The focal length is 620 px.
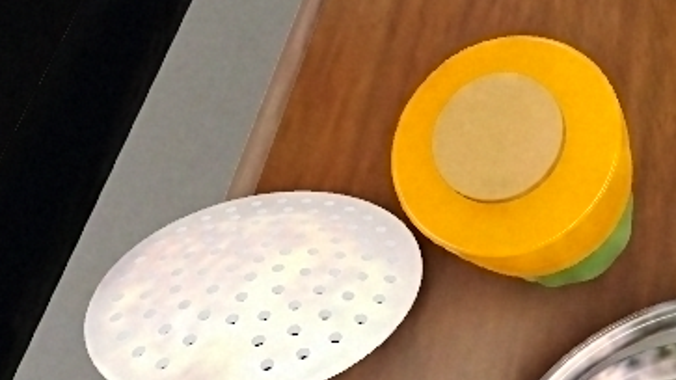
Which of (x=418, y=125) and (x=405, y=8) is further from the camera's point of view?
(x=405, y=8)

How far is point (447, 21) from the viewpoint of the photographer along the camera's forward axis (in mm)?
152

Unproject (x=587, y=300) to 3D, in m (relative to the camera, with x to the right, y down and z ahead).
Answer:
(0.051, 0.023, 0.123)

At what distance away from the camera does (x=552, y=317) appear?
0.405 feet

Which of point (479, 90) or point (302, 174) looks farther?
point (302, 174)

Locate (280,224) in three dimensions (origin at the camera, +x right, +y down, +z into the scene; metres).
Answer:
(-0.011, 0.007, 0.129)

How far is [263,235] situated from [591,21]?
93mm

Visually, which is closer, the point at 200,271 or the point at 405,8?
the point at 200,271

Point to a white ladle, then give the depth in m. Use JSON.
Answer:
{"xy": [213, 256], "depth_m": 0.122}

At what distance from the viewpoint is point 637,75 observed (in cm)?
13.6

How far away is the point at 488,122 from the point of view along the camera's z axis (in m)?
0.092

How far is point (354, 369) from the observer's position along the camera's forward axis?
130 millimetres

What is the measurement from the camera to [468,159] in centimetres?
9.2

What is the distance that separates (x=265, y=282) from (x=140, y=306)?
0.021 metres

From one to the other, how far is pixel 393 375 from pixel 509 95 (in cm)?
6.5

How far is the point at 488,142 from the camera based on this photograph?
9.0 cm

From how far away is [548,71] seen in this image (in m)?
0.091

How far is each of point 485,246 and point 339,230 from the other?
4.3 centimetres
